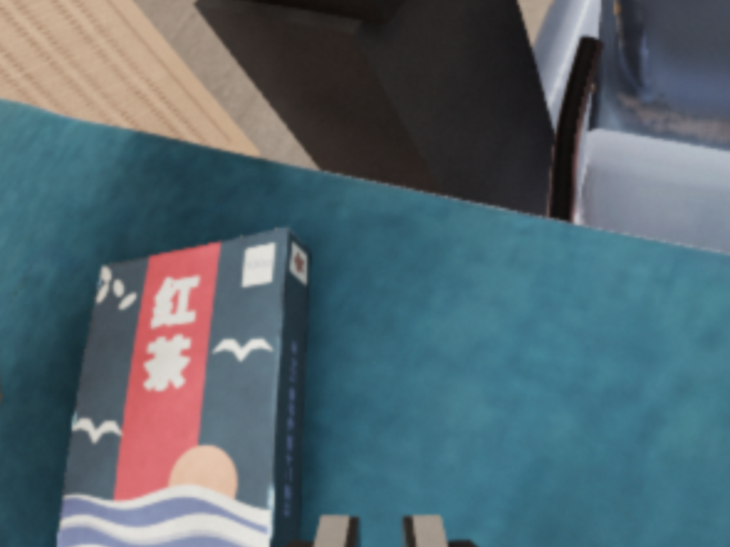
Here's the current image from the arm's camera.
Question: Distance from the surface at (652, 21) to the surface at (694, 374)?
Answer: 222 millimetres

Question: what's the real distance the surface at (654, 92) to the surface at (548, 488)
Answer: 282 millimetres

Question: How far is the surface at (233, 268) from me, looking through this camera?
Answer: 246 millimetres

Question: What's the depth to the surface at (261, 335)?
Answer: 228 millimetres

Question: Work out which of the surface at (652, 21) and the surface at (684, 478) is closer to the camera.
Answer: the surface at (684, 478)

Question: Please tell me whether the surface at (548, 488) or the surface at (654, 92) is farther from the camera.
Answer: the surface at (654, 92)

